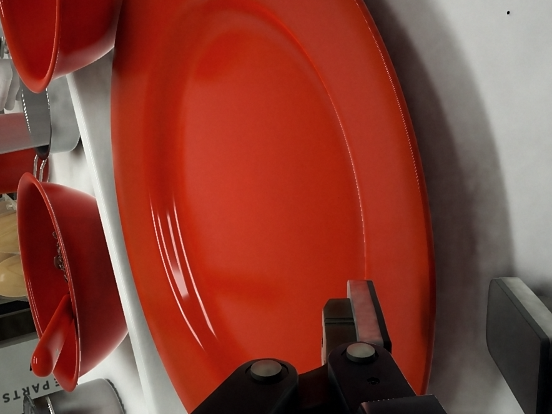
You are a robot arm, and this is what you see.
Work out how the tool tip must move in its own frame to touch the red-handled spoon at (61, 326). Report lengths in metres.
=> 0.180 meters to the left, 0.100 meters down, 0.190 meters forward
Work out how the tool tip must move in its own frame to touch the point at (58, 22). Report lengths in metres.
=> 0.151 meters to the left, 0.077 meters up, 0.155 meters forward
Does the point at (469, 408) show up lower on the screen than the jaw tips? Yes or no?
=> yes
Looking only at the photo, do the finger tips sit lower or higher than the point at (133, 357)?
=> higher
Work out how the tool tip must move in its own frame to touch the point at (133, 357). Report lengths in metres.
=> 0.171 meters to the left, 0.182 meters down, 0.298 meters forward
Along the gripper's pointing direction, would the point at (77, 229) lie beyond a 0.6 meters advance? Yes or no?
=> no
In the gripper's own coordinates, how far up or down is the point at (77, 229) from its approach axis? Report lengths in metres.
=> 0.055 meters down
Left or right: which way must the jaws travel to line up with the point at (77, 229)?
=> left
